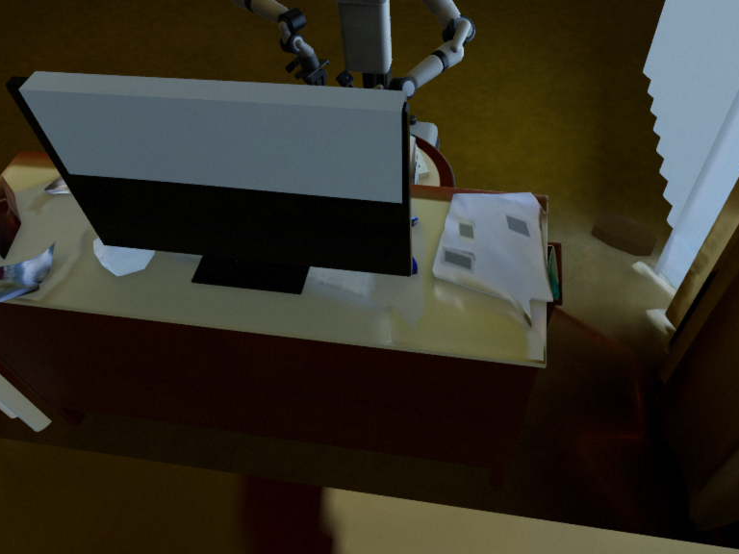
**Tell me the distance from the camera to the brown flat block at (x=624, y=239). Report lengths in meters. Format: JSON**
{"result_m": 2.41}

**Can you tell how much farther the camera is from the white printed papers at (x=504, y=267) than from the spot at (x=362, y=205)? Report lengths in meters. Format: JSON**
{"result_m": 0.22}

**Is the spot at (x=297, y=233) in front of the spot at (x=301, y=165), as seen from the camera? Format: JSON**
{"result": false}

